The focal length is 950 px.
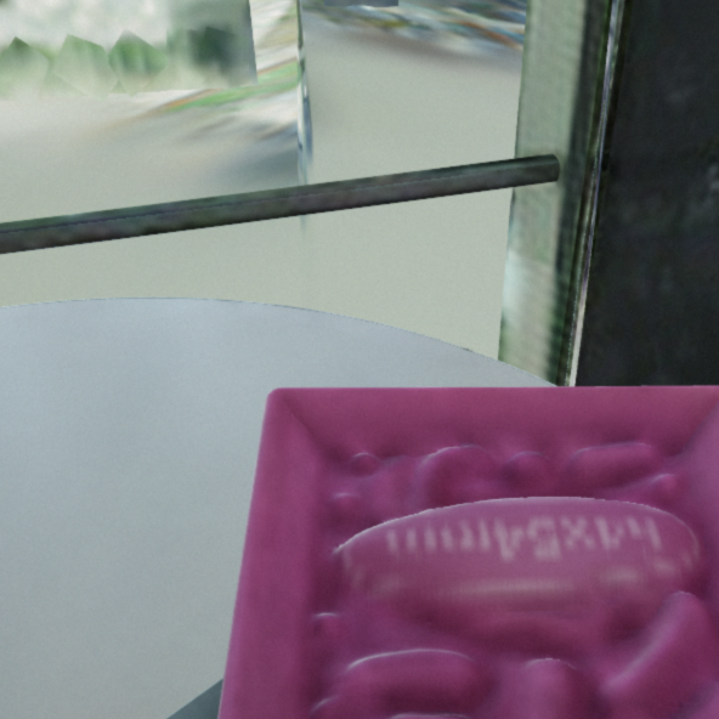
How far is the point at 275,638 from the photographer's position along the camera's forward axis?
0.083 m

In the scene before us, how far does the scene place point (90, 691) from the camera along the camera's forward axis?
464 mm

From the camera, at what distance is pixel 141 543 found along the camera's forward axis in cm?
54.3

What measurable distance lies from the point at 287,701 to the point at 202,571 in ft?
1.513

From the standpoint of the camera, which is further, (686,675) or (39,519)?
(39,519)

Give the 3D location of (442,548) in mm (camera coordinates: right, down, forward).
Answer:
(8, 18, 90)

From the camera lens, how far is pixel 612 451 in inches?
4.05

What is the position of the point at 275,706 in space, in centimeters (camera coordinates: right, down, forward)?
(-0.7, 2.9, 7.8)

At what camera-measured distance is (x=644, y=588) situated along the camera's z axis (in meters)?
0.087

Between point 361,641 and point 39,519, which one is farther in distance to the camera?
point 39,519

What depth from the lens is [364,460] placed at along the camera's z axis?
0.104 metres

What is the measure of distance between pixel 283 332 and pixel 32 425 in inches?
7.33

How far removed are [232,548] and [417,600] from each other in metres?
0.464

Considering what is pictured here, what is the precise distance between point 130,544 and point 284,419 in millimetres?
464

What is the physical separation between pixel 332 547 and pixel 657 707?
3.5 cm

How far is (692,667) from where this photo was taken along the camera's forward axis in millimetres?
81

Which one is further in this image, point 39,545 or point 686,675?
point 39,545

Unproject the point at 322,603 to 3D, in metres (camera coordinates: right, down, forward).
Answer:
(-0.004, 0.024, 0.090)

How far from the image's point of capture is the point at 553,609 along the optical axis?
0.086 meters

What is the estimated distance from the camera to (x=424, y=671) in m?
0.080
